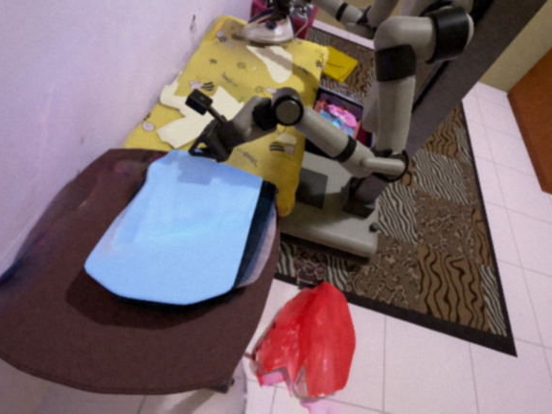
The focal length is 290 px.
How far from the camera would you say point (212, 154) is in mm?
655

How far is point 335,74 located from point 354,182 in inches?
52.48

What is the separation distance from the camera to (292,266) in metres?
1.316

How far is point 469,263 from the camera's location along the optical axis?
1499 millimetres

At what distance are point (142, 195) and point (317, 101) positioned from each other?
1406 millimetres

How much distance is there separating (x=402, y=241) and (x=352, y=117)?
2.444 feet

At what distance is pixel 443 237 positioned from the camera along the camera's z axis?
1561 millimetres

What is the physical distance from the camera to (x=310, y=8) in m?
2.087

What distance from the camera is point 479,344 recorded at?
1.268m

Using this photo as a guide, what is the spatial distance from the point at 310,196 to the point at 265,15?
32.32 inches

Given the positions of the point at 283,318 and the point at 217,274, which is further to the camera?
the point at 283,318

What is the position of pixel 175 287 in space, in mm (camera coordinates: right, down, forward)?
(-189, 153, 565)

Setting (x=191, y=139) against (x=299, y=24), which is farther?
(x=299, y=24)

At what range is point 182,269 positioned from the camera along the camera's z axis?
0.584m

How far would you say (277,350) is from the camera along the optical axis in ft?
3.499

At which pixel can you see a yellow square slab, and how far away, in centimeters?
(334,71), 219.7 centimeters

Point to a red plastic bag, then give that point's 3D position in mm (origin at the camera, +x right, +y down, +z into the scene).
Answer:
(318, 326), at (167, 465, 1103)

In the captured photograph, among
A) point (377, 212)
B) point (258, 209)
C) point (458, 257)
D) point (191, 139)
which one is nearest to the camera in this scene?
point (258, 209)

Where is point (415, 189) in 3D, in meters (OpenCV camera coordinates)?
(0.873, -0.111, 1.718)
